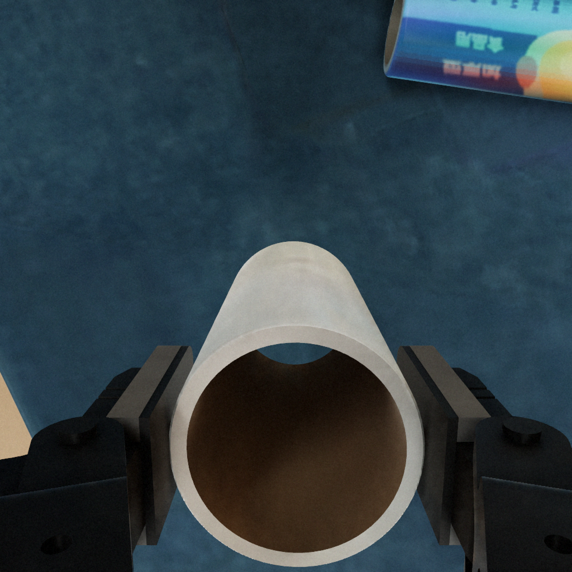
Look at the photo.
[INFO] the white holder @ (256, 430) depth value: 142mm.
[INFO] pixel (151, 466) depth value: 85mm.
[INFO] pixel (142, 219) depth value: 309mm.
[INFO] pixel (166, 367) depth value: 104mm.
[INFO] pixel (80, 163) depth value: 302mm.
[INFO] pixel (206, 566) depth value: 358mm.
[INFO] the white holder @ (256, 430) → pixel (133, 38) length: 232mm.
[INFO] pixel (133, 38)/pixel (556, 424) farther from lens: Pixel (556, 424).
